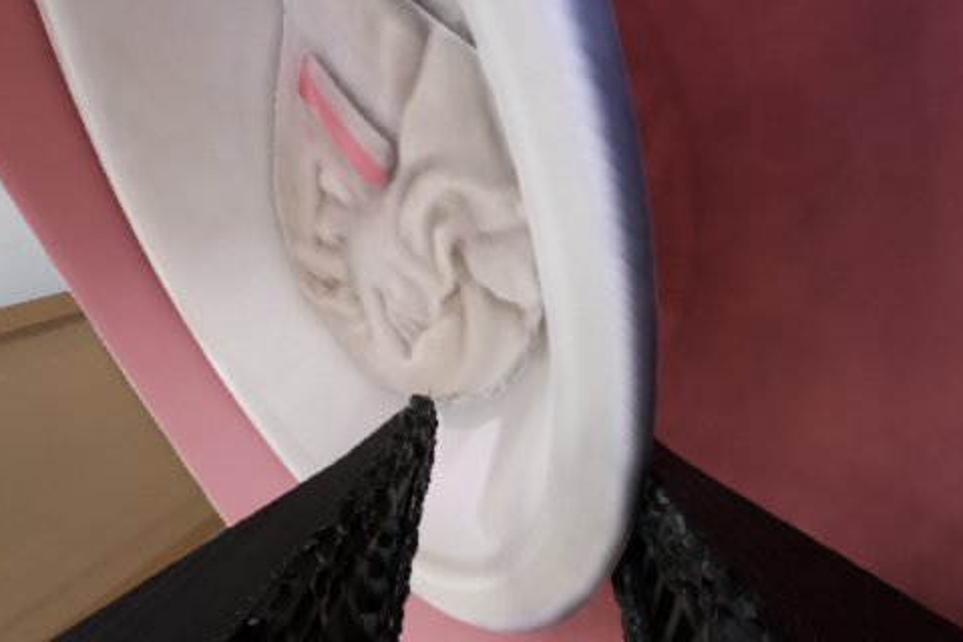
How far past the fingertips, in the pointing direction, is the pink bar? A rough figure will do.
13 cm
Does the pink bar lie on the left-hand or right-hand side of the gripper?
left
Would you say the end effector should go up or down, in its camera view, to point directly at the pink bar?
up
